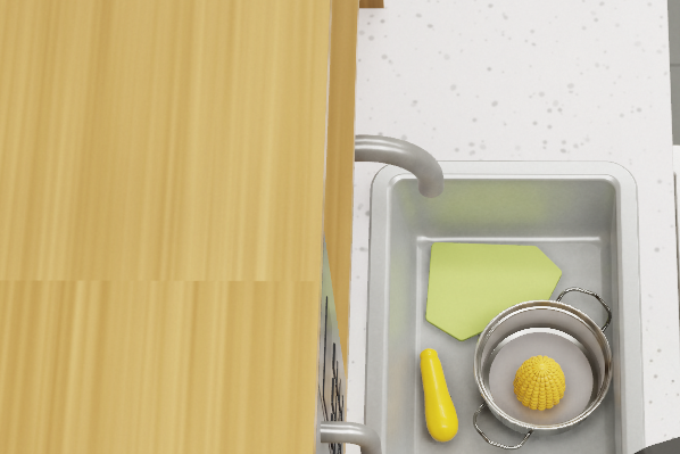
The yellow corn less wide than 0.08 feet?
no
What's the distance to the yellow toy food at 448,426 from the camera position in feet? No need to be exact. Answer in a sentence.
The yellow toy food at 448,426 sits about 5 feet away.
